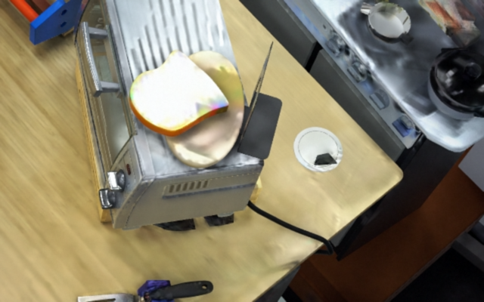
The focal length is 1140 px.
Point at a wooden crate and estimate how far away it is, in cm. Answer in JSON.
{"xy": [98, 178], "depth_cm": 192.2}
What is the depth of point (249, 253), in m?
1.99
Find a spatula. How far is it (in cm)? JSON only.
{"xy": [157, 291], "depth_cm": 187.3}
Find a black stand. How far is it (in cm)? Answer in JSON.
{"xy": [265, 120], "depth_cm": 181.9}
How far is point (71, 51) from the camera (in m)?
2.10
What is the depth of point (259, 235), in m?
2.00
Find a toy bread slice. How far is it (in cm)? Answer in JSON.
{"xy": [172, 85], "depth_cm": 177.0}
